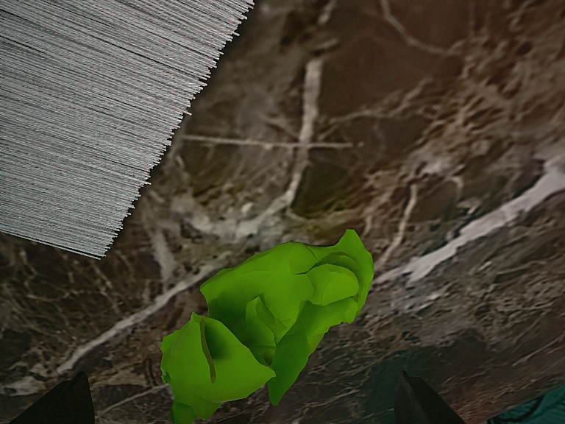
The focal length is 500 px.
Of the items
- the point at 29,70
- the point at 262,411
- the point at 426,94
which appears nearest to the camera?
the point at 29,70

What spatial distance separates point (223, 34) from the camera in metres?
0.09

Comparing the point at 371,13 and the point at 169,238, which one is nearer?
the point at 371,13

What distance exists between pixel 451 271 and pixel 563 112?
62 mm

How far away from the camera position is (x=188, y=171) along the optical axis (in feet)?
0.39

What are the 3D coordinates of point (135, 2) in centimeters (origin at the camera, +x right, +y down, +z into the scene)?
(-2.5, -3.5, 8.5)

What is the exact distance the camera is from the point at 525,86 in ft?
0.37

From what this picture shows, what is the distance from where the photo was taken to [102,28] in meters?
0.09

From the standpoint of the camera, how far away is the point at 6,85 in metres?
0.09

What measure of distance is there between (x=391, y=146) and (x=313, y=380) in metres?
0.12

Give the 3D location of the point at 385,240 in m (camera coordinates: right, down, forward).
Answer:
(0.030, 0.008, 0.147)

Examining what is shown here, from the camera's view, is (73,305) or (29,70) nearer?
(29,70)

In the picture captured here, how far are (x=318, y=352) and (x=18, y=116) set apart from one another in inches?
5.34

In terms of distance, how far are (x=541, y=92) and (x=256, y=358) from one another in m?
0.09

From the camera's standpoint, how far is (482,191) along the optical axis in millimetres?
137

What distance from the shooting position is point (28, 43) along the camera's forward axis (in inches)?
3.41

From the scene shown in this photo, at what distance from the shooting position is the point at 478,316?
18.7 cm
